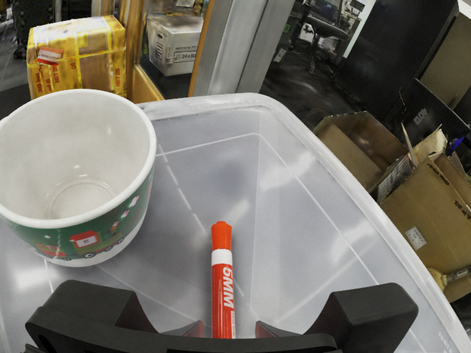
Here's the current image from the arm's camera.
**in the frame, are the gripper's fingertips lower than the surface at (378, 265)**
yes

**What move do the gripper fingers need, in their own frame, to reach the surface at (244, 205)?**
right: 15 millimetres, up: 32 millimetres, forward: 127 millimetres

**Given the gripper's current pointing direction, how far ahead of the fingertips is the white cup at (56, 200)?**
59 millimetres

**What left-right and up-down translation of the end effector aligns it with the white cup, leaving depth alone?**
left: 152 millimetres, up: 62 millimetres

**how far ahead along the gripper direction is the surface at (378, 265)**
92 millimetres

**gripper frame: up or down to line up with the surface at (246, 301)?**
down

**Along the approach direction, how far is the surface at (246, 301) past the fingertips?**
43 millimetres

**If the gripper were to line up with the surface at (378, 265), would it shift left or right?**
right

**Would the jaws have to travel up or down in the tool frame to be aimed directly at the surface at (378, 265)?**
down

